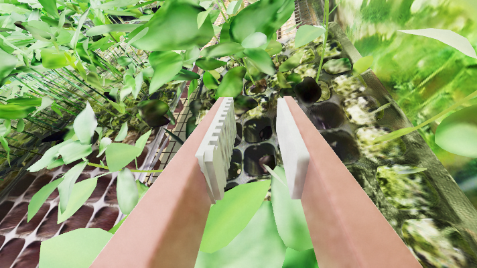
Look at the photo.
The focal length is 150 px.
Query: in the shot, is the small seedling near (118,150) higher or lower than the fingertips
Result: Lower
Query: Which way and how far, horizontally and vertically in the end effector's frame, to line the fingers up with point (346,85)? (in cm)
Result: 12 centimeters to the right, 2 centimeters down
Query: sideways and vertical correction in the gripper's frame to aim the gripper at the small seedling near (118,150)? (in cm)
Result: 10 centimeters to the left, 3 centimeters down
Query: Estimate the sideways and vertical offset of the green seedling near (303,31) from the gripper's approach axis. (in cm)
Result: 3 centimeters to the right, 4 centimeters up
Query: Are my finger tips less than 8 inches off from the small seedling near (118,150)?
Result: Yes
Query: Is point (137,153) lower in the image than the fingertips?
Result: Yes
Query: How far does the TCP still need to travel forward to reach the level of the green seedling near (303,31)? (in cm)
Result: 6 centimeters
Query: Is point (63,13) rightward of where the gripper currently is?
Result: No
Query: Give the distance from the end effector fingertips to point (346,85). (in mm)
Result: 173 millimeters
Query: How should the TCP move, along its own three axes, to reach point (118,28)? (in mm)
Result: 181 millimeters to the left, 43 millimeters up, 167 millimeters forward
